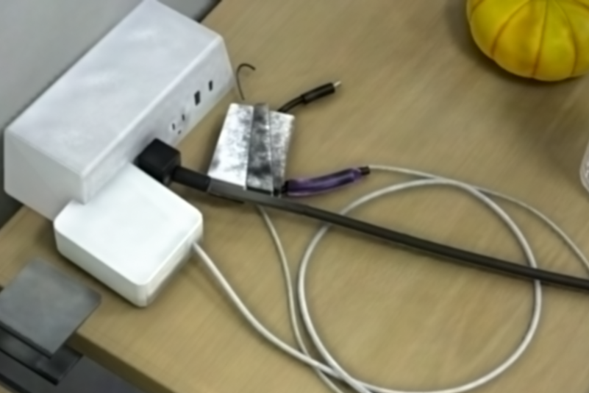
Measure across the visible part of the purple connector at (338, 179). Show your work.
True span ≈ 6.4 cm
Edge pixels: (287, 188), (369, 174)
Apparent span = √((369 − 287)² + (188 − 174)²) = 83 px
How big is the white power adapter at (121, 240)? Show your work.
True span ≈ 8.0 cm
Edge pixels: (96, 277), (161, 184)
Apparent span = √((161 − 96)² + (277 − 184)²) = 113 px
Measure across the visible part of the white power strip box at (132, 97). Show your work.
True span ≈ 18.5 cm
Edge pixels: (21, 201), (207, 28)
Apparent span = √((207 − 21)² + (201 − 28)²) = 254 px
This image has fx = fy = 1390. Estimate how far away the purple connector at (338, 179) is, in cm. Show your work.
Distance = focal length × true span / apparent span = 1390 × 6.4 / 83 = 107.2 cm
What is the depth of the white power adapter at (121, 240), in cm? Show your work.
Distance = focal length × true span / apparent span = 1390 × 8.0 / 113 = 98.4 cm
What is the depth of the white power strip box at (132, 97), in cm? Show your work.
Distance = focal length × true span / apparent span = 1390 × 18.5 / 254 = 101.2 cm
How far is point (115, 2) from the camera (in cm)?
107.8
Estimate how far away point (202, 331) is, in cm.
94.7
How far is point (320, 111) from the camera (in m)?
1.062
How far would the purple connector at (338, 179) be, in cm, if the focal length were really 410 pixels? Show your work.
Distance = focal length × true span / apparent span = 410 × 6.4 / 83 = 31.6 cm
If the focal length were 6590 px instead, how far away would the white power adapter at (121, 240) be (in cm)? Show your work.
Distance = focal length × true span / apparent span = 6590 × 8.0 / 113 = 466.5 cm
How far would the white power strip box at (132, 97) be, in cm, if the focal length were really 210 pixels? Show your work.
Distance = focal length × true span / apparent span = 210 × 18.5 / 254 = 15.3 cm
